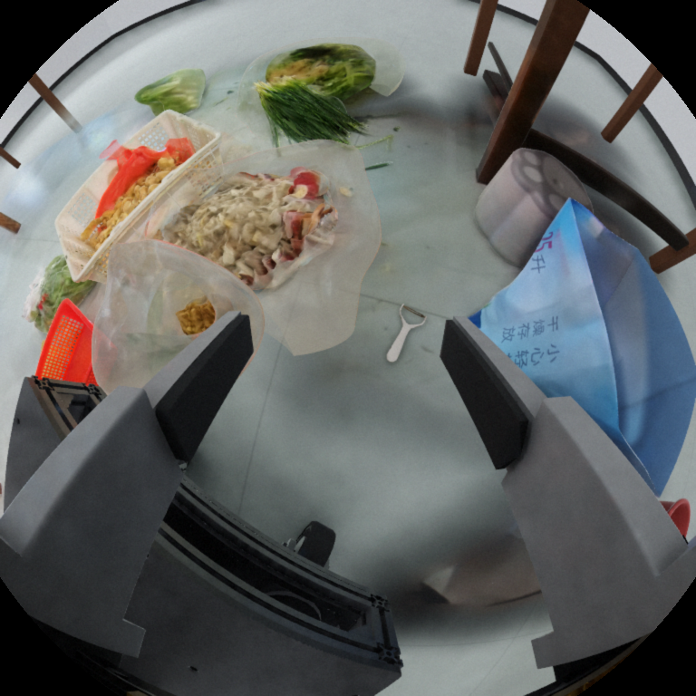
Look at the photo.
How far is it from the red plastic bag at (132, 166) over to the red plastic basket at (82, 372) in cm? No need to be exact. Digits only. 59
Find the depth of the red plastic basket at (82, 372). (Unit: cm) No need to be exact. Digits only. 54
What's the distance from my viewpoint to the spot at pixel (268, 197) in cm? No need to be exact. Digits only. 57
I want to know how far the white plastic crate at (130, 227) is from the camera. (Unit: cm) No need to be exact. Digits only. 47
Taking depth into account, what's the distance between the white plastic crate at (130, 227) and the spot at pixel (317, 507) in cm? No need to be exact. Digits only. 72
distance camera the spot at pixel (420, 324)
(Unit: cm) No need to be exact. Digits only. 56
